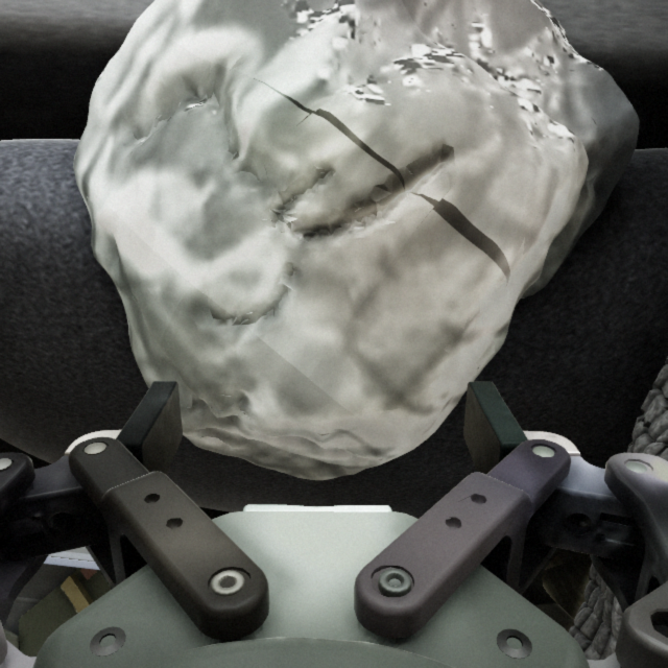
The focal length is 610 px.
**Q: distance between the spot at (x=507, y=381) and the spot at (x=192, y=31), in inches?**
Roughly 8.4 inches

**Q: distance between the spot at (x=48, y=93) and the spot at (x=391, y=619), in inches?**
Roughly 14.3 inches

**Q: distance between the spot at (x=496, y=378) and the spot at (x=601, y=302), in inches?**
Roughly 2.4 inches

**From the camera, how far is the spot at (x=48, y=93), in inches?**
Roughly 13.8 inches

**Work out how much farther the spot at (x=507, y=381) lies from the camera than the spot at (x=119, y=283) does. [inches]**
Roughly 1.6 inches

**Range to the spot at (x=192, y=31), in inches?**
Roughly 9.8 inches

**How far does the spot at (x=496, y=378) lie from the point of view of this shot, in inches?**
Roughly 11.9 inches

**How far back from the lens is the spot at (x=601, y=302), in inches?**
Roughly 11.3 inches

